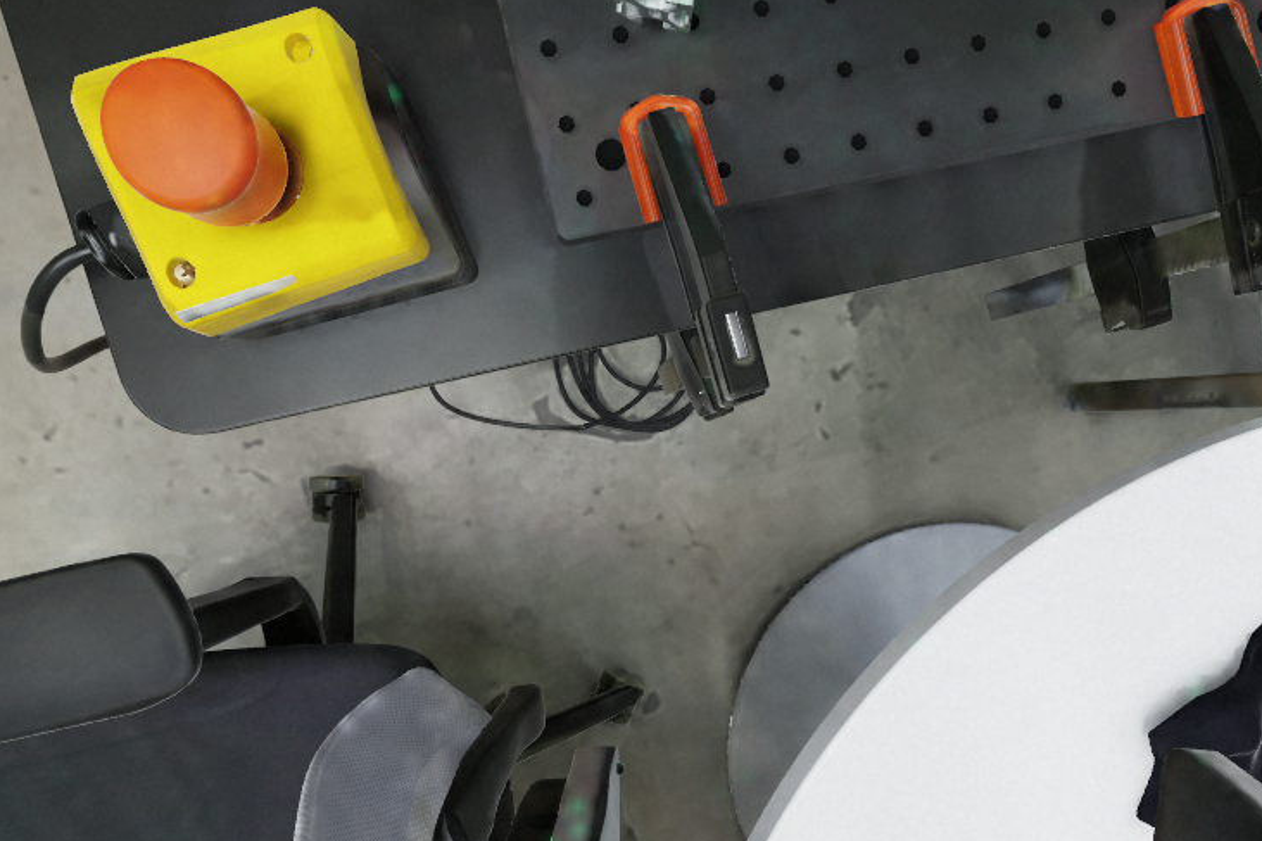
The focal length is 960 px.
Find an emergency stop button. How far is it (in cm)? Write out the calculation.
Location: (192, 161)
Edge pixels: (143, 196), (239, 95)
Size in the image = √((239 − 143)² + (196 − 95)²) = 139 px
Physical size ≈ 3.5 cm
Depth = focal length × physical size / size in the image = 960 × 3.5 / 139 = 24.2 cm
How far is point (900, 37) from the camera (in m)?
0.347
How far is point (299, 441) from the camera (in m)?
1.133
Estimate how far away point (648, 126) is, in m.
0.330
